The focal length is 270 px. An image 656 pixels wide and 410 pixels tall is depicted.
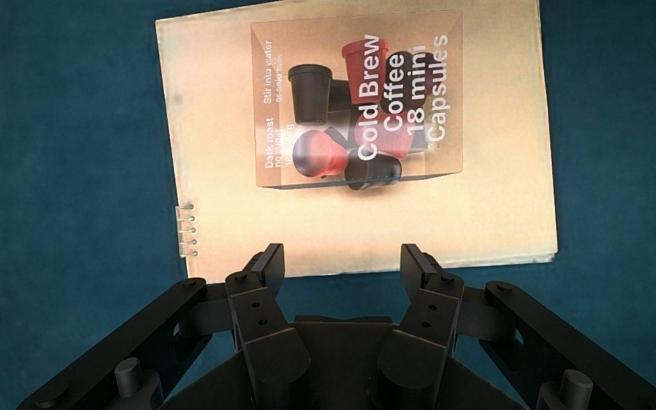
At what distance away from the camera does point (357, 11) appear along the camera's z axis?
20.9 centimetres

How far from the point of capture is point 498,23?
0.204m

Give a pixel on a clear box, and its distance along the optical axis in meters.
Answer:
(324,109), 0.146 meters

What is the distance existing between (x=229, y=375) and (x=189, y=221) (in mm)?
182

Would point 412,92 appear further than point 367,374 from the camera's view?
Yes

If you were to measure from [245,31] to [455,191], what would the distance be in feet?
0.681

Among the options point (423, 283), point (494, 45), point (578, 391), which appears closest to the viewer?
point (578, 391)

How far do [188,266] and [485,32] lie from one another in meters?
0.297

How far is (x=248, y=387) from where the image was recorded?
61 millimetres

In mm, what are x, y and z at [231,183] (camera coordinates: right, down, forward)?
(-78, -17, 218)

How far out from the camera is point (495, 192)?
208mm

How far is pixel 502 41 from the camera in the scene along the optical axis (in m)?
0.205

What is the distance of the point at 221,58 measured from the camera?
0.706ft

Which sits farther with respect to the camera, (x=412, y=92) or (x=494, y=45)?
(x=494, y=45)

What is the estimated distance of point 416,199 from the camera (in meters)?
0.211

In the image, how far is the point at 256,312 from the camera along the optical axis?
78 millimetres

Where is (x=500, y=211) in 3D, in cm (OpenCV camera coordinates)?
(13.3, 0.5, 20.8)

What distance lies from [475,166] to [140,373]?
0.740 ft
